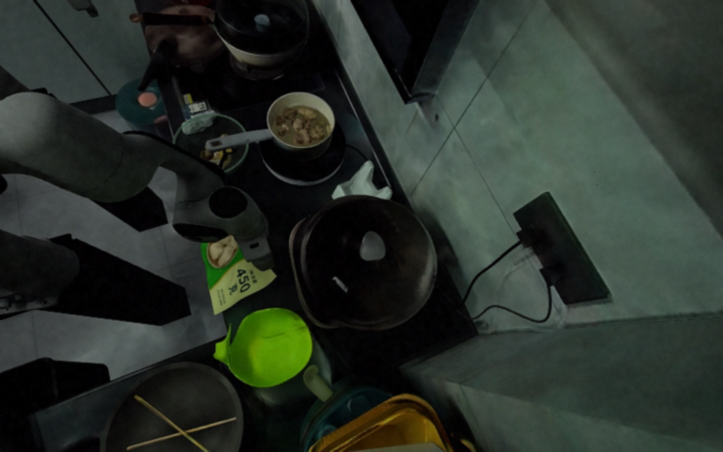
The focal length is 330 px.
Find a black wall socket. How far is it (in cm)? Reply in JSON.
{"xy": [575, 264], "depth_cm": 50.2}
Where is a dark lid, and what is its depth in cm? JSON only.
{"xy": [390, 265], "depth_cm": 69.1}
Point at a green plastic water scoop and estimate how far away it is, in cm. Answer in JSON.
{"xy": [284, 338], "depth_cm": 87.3}
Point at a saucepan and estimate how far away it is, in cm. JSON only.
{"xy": [292, 150], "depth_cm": 92.7}
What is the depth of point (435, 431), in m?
0.486
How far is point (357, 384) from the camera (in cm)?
69.4
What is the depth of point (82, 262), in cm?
88.0
